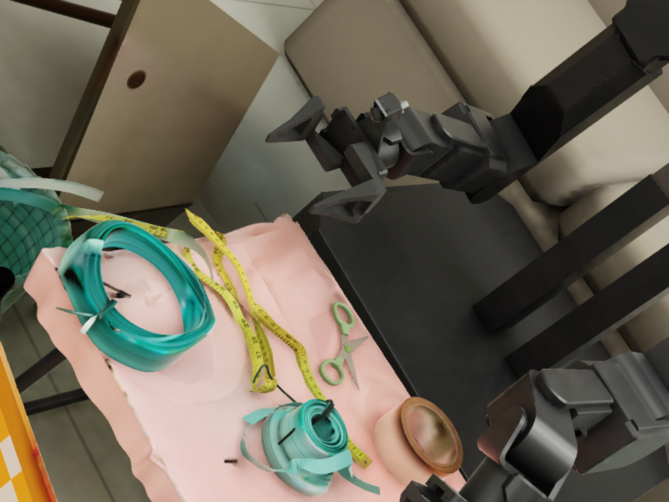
is the green handled scissors seen at (344, 349) behind the large teal strip coil seen at (91, 295) depth-wise
Write 1 for yes and 0 for no. -> 1
is pixel (590, 356) behind the brown tape roll seen at (401, 418) depth-wise
Write 1 for yes and 0 for no. -> 1
is pixel (429, 489) behind the yellow measuring tape seen at (260, 346) depth-wise
Write 1 for yes and 0 for no. -> 0
is pixel (376, 493) behind pixel (532, 264) depth-wise
Write 1 for yes and 0 for no. -> 0
is pixel (217, 200) behind pixel (260, 383) depth-wise
Write 1 for yes and 0 for no. -> 1
Can you tell how far the turquoise strip seen at (328, 468) is from the camera (feet)? -> 4.0 feet.
